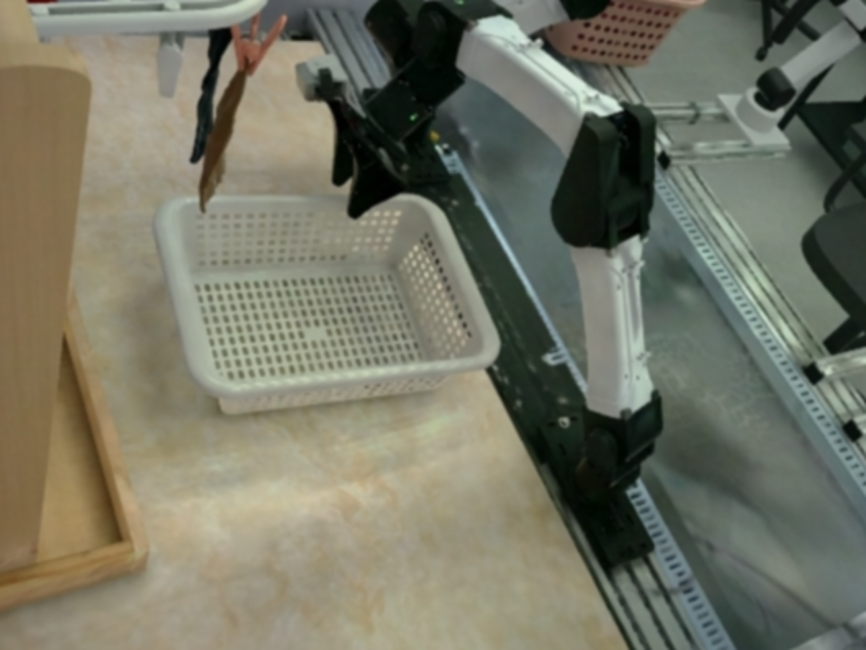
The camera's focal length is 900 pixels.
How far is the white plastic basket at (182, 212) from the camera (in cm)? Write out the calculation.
Real size ≈ 35.0 cm
Edges: (170, 309), (471, 272)
Size in pixels = √((471 - 170)² + (309 - 272)²) = 303 px
Depth = focal length · real size / size in pixels = 900 · 35.0 / 303 = 104.0 cm
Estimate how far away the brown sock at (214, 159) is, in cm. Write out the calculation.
Real size ≈ 10.6 cm
Edges: (202, 212), (235, 73)
Size in pixels = √((235 - 202)² + (212 - 73)²) = 143 px
Depth = focal length · real size / size in pixels = 900 · 10.6 / 143 = 66.7 cm
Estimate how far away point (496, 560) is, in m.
1.003
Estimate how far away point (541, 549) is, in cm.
103.3
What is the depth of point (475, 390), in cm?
113.2
